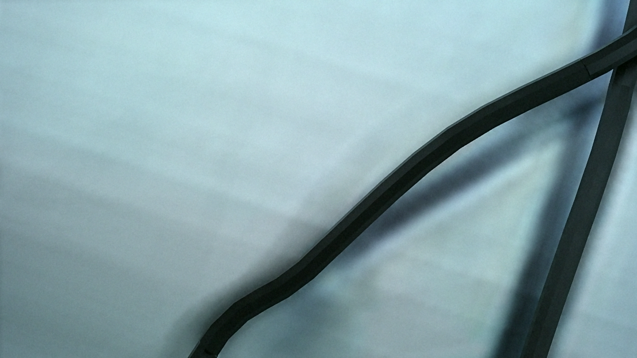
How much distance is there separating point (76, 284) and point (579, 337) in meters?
0.124

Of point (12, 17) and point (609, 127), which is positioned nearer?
point (609, 127)

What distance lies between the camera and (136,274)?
19.52 inches

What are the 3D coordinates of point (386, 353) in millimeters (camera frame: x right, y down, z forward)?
(16, 42, 485)

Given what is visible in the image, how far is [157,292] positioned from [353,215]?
2.13 inches

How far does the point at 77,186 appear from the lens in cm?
50.1

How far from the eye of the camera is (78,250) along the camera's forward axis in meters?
0.499

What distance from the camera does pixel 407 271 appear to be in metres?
0.487

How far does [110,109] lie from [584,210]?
0.397ft

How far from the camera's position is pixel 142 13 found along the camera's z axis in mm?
506

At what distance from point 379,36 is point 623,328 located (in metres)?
0.093

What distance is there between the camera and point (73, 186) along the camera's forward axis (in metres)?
0.501

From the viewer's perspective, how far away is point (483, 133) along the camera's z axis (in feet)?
1.551

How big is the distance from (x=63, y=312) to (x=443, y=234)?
0.313 feet

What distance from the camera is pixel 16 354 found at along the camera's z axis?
49.6 cm

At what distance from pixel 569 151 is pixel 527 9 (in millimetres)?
37

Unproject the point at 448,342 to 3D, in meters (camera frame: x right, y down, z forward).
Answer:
(0.031, 0.039, 0.483)

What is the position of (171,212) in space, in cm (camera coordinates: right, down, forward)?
(-3.6, 0.8, 49.7)

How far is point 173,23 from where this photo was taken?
505 millimetres
